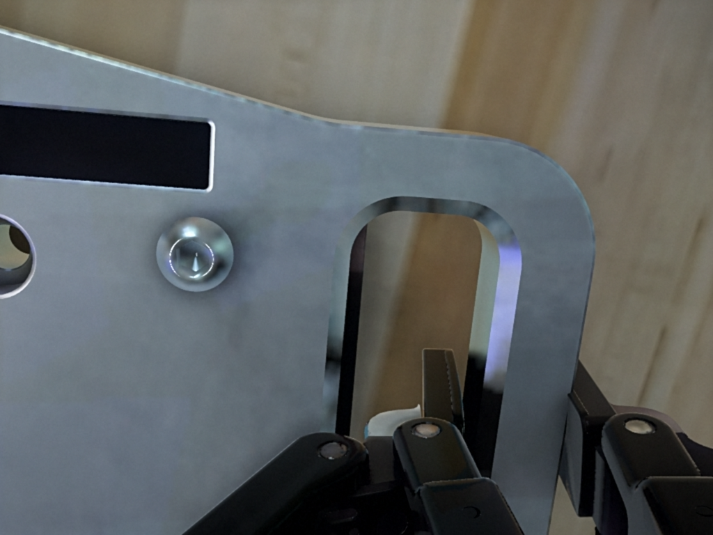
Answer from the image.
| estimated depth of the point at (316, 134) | 12.7 centimetres |
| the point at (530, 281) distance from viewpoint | 13.6 centimetres |
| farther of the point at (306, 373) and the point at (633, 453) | the point at (306, 373) |
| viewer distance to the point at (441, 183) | 13.1 centimetres |
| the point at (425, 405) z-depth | 14.0 centimetres |
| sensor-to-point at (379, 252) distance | 18.9 centimetres |
